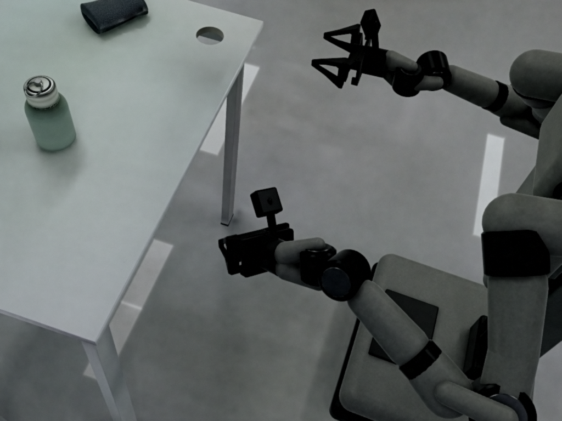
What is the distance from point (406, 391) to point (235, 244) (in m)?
0.746

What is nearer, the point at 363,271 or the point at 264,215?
the point at 363,271

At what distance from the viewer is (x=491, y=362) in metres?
0.813

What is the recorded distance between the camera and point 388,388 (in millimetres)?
1467

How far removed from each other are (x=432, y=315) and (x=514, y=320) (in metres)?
0.809

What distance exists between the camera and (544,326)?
1.234 metres

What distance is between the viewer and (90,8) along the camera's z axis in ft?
4.045

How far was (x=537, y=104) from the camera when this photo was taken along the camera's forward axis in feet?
3.541

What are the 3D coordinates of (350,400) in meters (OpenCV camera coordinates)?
(0.171, 0.470, 1.455)

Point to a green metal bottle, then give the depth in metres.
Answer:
(49, 126), 1.014 metres

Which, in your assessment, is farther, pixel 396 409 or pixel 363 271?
pixel 396 409

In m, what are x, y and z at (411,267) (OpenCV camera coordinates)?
(0.369, 0.162, 1.670)

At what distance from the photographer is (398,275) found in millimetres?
1652

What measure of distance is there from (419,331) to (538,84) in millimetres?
491

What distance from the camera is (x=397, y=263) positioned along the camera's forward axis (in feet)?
5.493

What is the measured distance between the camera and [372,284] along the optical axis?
2.804 ft

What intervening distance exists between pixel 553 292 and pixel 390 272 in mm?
563

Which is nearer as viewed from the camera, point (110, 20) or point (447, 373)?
point (447, 373)
